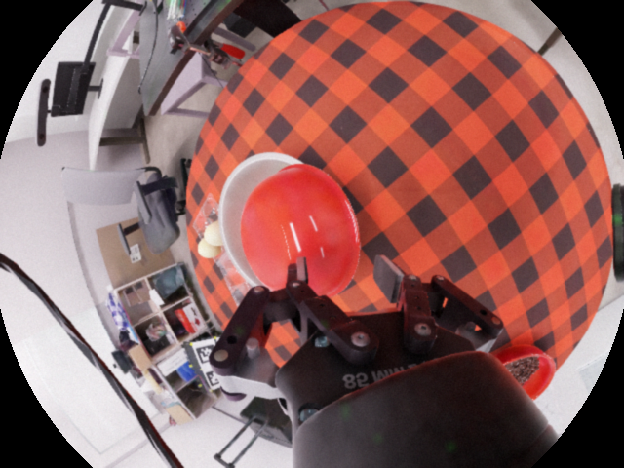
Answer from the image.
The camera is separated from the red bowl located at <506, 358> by 19 centimeters.
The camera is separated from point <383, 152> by 26 centimeters.
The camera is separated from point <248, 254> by 25 centimeters.
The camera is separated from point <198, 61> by 73 centimeters.
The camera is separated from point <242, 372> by 7 centimeters.
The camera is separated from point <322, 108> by 28 centimeters.
